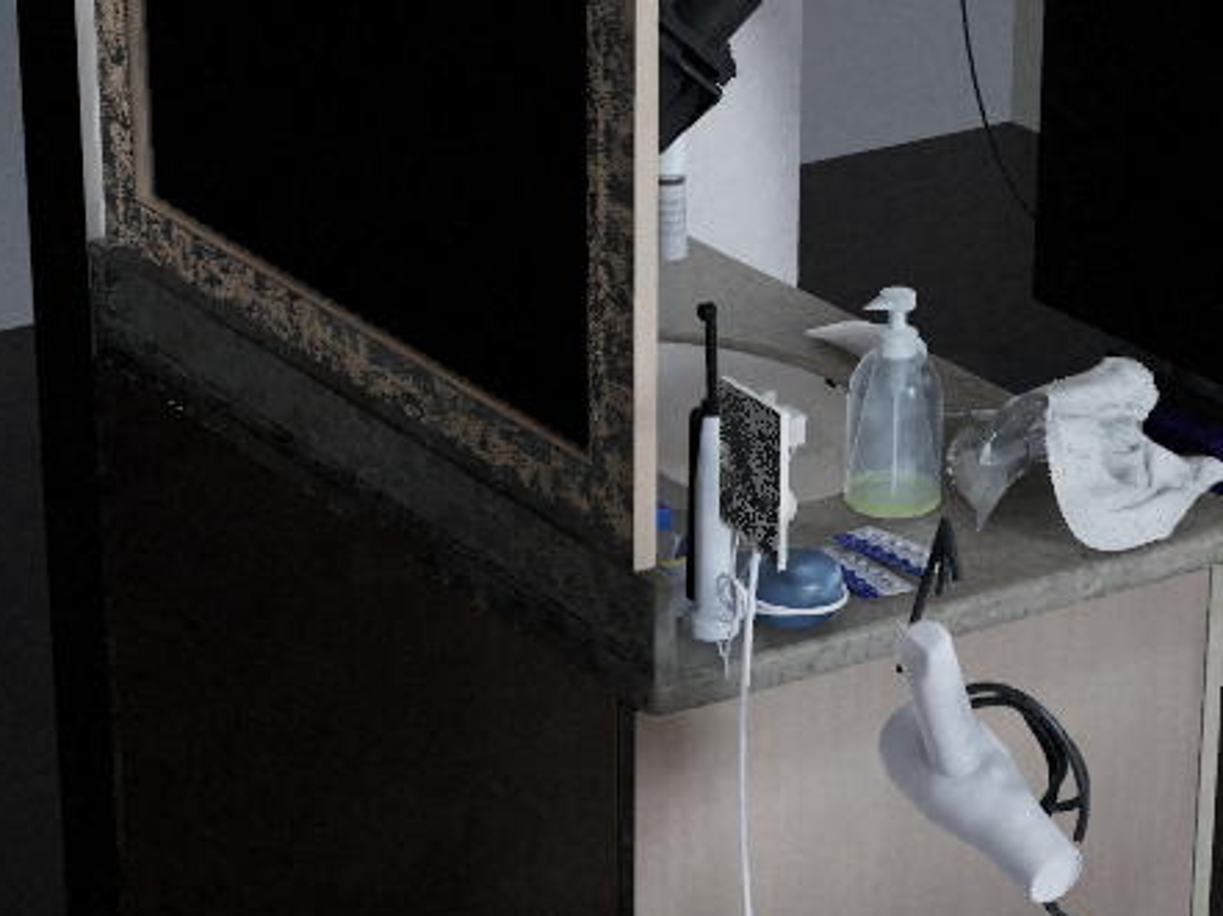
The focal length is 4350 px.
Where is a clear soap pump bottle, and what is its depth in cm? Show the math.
Location: (892, 413)
Edges: (891, 517), (899, 287)
Apparent size = √((899 − 891)² + (517 − 287)²) = 230 px
True size ≈ 18.1 cm
Depth = focal length × true size ÷ apparent size = 4350 × 18.1 ÷ 230 = 342.3 cm
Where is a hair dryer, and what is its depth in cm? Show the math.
Location: (942, 731)
Edges: (910, 804), (1006, 747)
Apparent size = √((1006 − 910)² + (804 − 747)²) = 112 px
True size ≈ 7.5 cm
Depth = focal length × true size ÷ apparent size = 4350 × 7.5 ÷ 112 = 291.3 cm
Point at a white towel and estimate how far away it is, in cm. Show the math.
Location: (1149, 496)
Edges: (1056, 381), (1114, 550)
Apparent size = √((1114 − 1056)² + (550 − 381)²) = 179 px
True size ≈ 13.9 cm
Depth = focal length × true size ÷ apparent size = 4350 × 13.9 ÷ 179 = 337.8 cm
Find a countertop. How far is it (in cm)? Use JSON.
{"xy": [643, 626], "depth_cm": 312.0}
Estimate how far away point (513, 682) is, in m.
4.196
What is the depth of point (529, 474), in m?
3.255
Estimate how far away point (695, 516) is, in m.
3.170
